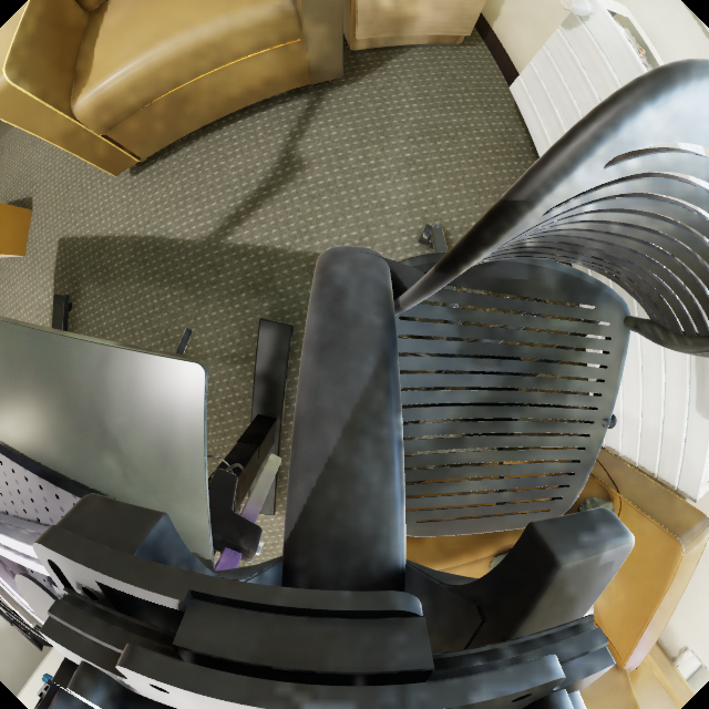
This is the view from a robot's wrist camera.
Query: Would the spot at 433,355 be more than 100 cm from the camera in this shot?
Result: no
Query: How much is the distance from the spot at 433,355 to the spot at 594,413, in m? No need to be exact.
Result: 0.32 m
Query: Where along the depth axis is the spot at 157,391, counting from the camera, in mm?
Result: 196 mm
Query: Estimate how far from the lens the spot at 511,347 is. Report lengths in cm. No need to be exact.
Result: 50 cm
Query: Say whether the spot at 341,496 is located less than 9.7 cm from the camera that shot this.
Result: no
